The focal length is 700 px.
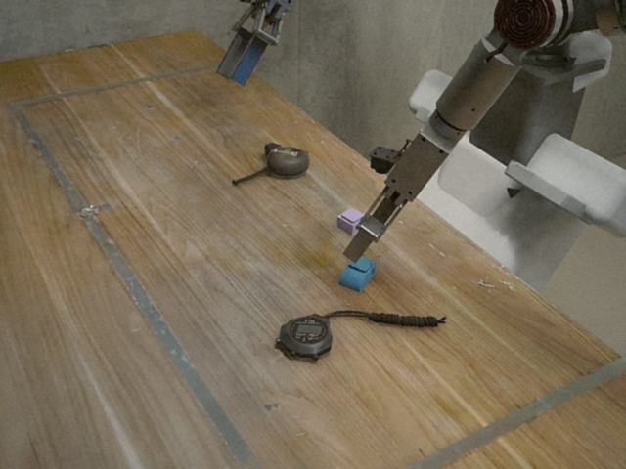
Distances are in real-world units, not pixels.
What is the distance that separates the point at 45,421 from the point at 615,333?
1.867m

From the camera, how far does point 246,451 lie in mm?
718

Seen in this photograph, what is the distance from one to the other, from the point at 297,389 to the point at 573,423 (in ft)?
1.002

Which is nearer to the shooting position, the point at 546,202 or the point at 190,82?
the point at 546,202

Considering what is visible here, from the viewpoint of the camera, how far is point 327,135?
128.2 cm

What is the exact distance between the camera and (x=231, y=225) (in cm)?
104.1

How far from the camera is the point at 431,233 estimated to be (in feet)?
3.425

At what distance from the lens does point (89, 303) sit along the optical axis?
2.921 ft

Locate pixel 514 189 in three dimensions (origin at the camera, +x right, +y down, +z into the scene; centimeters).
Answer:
(37.6, -8.5, 129.7)

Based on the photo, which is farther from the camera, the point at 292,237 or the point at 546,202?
the point at 546,202

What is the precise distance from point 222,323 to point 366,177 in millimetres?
415

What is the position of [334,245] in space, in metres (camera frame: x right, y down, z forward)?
(0.030, 0.016, 1.009)

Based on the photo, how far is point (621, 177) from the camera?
3.822 feet

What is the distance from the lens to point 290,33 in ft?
6.065

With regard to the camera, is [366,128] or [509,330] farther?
[366,128]

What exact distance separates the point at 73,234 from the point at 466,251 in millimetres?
568

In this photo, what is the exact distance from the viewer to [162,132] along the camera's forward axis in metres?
1.267

